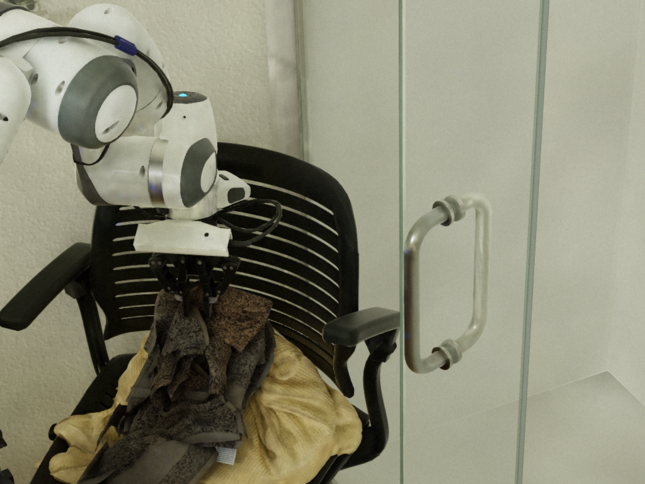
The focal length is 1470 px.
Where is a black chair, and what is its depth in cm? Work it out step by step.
Position in the image: (380, 338)
Opposite edges: (257, 146), (375, 458)
Size in pixels = sqrt((375 - 257)^2 + (458 - 146)^2) = 334 px
True size: about 53.8 cm
Distance = focal length * true size / size in pixels = 1470 * 53.8 / 334 = 236.8 cm
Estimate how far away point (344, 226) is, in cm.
219.1
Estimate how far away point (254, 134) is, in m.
2.544
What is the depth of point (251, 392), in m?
2.254
